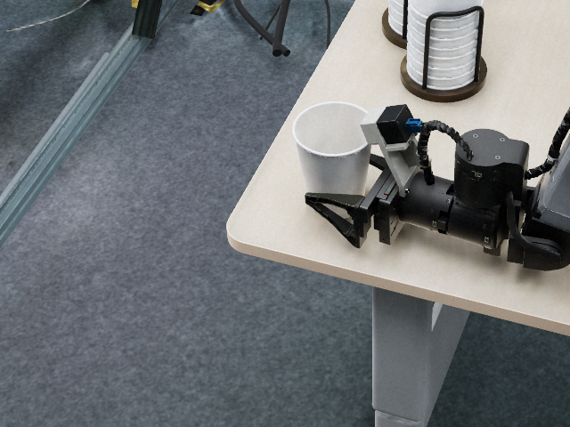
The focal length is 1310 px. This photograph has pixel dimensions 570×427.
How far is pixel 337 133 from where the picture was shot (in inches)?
57.13

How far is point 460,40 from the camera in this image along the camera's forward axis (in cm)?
153.7

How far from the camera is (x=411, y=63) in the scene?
1.595m

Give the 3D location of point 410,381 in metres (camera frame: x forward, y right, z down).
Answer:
(1.577, 0.150, 0.202)

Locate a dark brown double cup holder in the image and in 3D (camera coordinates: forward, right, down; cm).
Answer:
(411, 87), at (159.5, 15.3, -15.3)

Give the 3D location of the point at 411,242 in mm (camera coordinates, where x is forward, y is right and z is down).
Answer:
(1425, 137, 31)

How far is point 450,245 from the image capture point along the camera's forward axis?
1.419 metres

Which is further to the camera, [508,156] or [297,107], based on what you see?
[297,107]

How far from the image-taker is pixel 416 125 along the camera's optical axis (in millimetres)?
1322

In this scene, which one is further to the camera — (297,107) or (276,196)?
(297,107)

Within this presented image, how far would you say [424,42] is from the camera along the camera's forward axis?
1.548 metres

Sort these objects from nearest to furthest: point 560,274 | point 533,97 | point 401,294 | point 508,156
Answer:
point 508,156
point 560,274
point 401,294
point 533,97

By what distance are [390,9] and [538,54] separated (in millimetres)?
195

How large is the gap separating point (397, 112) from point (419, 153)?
0.048 metres

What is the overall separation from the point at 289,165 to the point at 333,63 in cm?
19.3

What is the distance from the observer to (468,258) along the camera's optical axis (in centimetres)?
140.5

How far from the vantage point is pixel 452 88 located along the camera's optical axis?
1.582 metres

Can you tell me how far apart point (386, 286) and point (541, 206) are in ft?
0.638
